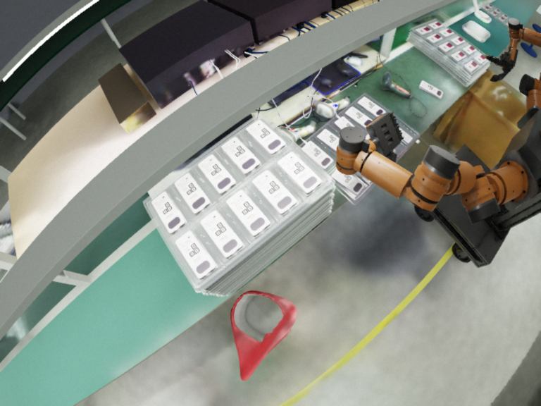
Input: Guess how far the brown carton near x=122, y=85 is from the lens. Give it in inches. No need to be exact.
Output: 30
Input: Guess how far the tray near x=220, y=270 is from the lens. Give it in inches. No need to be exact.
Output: 28
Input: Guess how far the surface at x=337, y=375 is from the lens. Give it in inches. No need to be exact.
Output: 56
